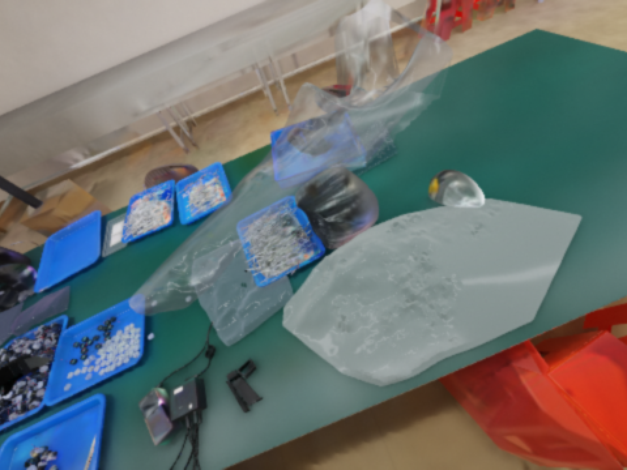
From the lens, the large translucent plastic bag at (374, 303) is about six hundred ninety-six millimetres away.
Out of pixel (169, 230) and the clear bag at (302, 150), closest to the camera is the clear bag at (302, 150).
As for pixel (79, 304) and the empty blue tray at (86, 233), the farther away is the empty blue tray at (86, 233).
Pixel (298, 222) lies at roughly nine hundred sixty-nine millimetres from the camera.
